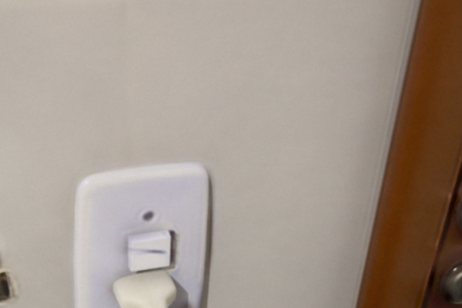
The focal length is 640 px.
> Teleop here, how wide is the white rocker switch so I can set the jaws, in m?
0.025
